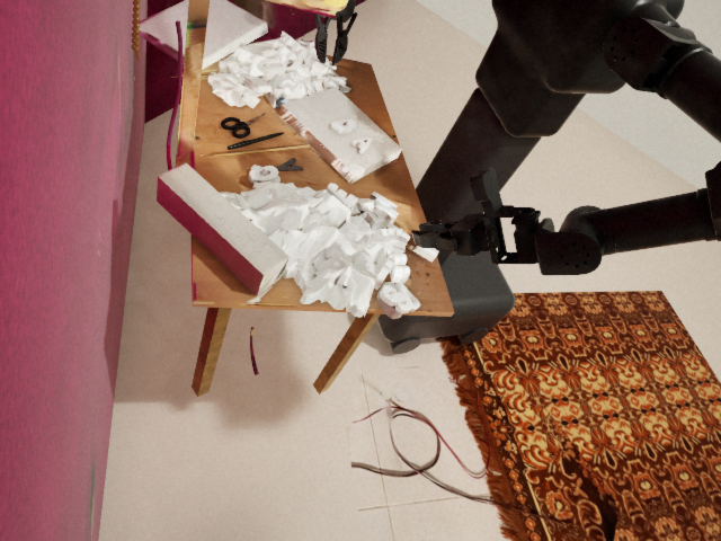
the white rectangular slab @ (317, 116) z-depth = 1.21 m.
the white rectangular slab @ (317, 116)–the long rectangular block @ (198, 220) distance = 0.46 m.
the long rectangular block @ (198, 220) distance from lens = 0.89 m.
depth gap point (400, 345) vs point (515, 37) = 0.56 m.
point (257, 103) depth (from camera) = 1.20 m.
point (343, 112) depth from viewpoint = 1.26 m.
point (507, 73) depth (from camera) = 1.14 m.
